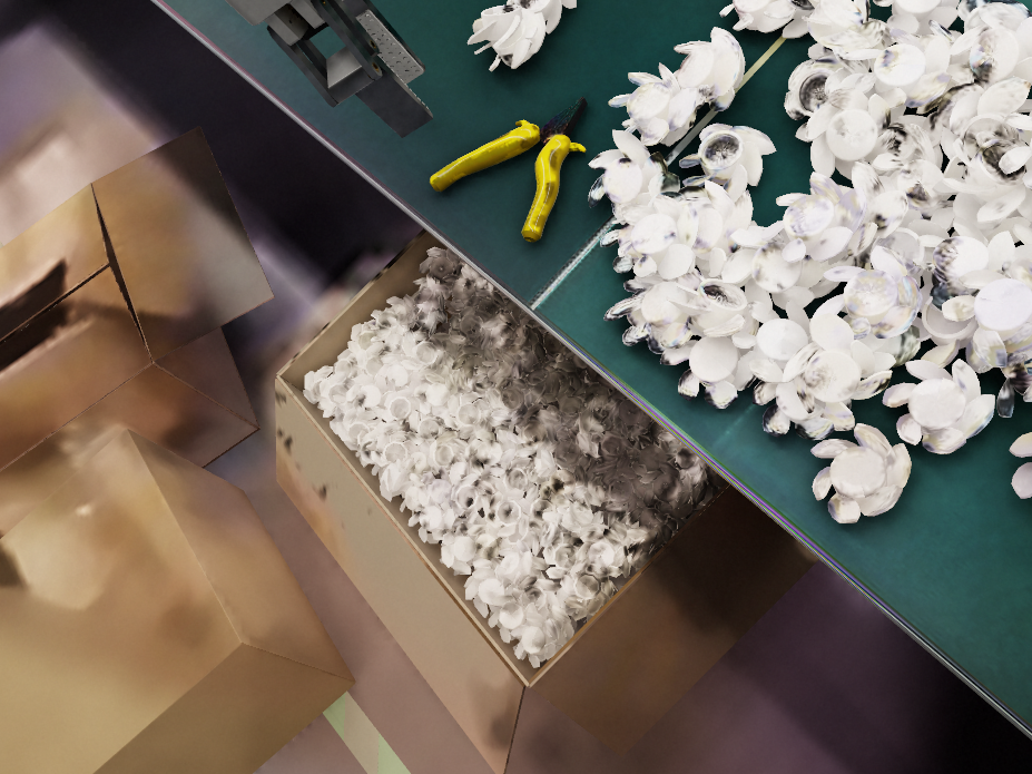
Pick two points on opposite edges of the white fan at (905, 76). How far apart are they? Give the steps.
Real size: about 3.8 cm
Opposite edges: (890, 46), (920, 106)
Apparent size = sqrt((920 - 890)^2 + (106 - 46)^2) = 67 px
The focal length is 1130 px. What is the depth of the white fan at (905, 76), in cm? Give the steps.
Distance from the camera = focal length * real size / apparent size = 1130 * 3.8 / 67 = 64.1 cm
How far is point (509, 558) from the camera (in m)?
1.143
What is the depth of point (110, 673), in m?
1.318
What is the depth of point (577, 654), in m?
1.052
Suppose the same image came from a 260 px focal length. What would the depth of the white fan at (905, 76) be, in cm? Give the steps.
Distance from the camera = focal length * real size / apparent size = 260 * 3.8 / 67 = 14.7 cm
